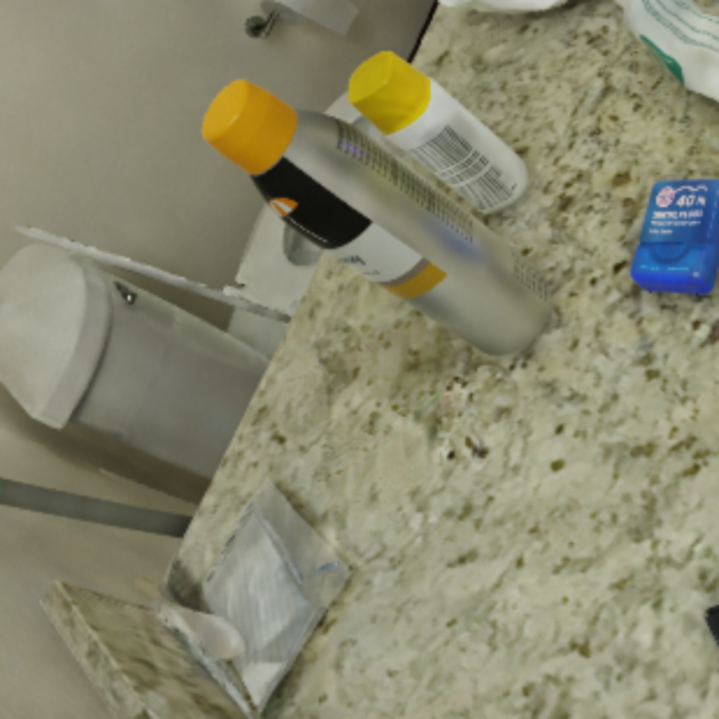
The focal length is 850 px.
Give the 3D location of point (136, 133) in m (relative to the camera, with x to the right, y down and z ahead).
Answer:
(-0.439, -0.449, 1.602)

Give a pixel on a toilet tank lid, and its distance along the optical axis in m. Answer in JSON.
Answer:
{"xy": [59, 326], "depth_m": 0.987}

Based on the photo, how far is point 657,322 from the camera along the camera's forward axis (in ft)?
1.225

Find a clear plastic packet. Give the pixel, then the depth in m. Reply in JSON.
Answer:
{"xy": [289, 573], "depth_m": 0.468}

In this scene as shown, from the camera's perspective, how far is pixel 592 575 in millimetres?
348

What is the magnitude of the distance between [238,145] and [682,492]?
22.7 cm

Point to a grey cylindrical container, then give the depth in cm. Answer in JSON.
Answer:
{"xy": [322, 198], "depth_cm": 33.1}

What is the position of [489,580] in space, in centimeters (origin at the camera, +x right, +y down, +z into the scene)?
(6.2, 10.2, 38.4)

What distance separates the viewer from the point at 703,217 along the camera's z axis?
353 mm

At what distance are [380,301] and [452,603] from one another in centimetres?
19.9

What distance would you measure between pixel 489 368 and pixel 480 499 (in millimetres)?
69

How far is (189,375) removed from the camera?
42.37 inches

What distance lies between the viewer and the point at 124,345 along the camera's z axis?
1.001 meters

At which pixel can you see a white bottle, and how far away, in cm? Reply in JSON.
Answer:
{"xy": [475, 147], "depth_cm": 43.2}

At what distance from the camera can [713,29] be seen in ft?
1.200

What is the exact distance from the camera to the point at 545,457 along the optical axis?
1.279 ft

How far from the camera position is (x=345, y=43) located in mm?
1854

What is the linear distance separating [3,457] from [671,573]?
2.381ft
